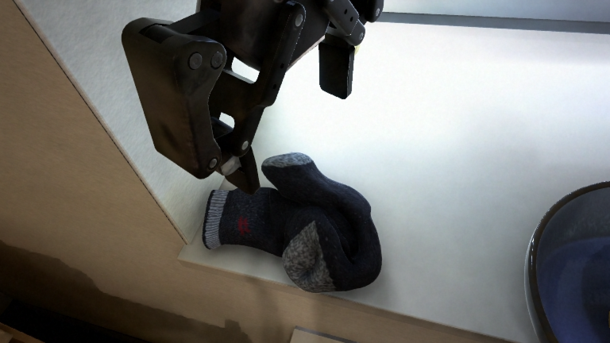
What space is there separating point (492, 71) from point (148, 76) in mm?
457

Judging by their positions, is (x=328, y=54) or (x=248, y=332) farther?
(x=248, y=332)

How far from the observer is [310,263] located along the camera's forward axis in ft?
1.01

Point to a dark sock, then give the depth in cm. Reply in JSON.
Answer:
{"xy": [303, 206], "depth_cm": 33.1}

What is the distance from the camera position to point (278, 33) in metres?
0.15

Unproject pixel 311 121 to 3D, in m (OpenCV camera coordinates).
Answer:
(0.008, -0.060, 0.453)

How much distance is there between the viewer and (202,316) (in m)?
0.57

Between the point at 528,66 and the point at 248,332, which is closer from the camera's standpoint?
the point at 528,66

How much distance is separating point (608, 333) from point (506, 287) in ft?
0.22

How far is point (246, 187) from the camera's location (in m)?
0.20

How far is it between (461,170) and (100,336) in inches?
44.75

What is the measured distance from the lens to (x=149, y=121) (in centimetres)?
15.1

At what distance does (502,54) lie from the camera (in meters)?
0.49

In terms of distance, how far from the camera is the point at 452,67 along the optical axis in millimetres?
487

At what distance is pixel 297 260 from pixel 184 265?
12.4cm

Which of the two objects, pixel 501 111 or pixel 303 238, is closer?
pixel 303 238

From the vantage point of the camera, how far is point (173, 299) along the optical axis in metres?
0.55

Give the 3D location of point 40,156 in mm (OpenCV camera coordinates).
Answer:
(-210, -12, 304)
